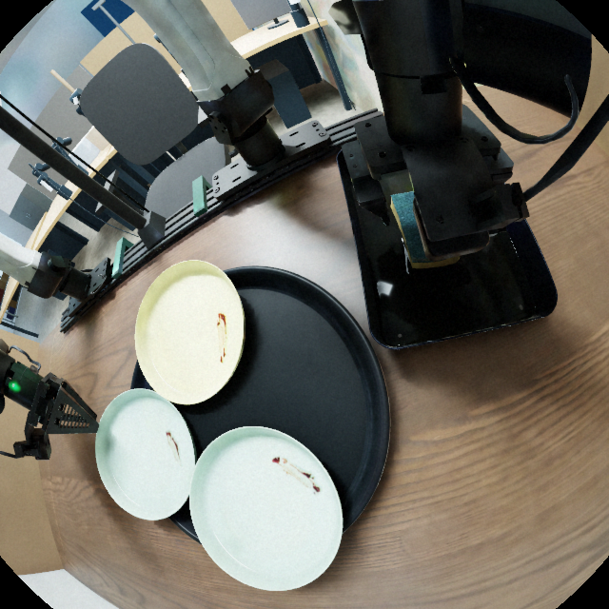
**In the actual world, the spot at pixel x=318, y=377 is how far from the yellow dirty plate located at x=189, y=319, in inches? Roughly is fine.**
7

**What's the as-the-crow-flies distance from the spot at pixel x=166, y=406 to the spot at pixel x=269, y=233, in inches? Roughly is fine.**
11

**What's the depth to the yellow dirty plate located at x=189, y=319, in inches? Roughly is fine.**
13

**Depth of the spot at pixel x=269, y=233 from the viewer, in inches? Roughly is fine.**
14

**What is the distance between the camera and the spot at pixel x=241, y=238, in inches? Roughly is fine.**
15

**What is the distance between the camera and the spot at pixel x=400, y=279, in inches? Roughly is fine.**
11

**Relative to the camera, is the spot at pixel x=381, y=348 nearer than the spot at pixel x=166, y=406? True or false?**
true

